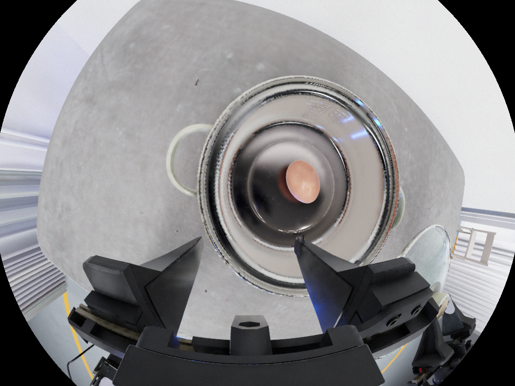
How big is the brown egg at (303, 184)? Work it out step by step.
Real size ≈ 5.3 cm
Endpoints: (303, 160), (303, 202)
Size in the image = 202 − 160 = 42 px
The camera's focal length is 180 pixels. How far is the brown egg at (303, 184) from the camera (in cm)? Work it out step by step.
Distance = focal length × real size / size in the image = 180 × 5.3 / 42 = 22.7 cm
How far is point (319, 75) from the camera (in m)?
0.300
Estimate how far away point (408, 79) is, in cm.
29.7
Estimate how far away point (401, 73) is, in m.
0.296
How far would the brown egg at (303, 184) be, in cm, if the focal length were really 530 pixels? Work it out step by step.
Distance = focal length × real size / size in the image = 530 × 5.3 / 42 = 66.9 cm
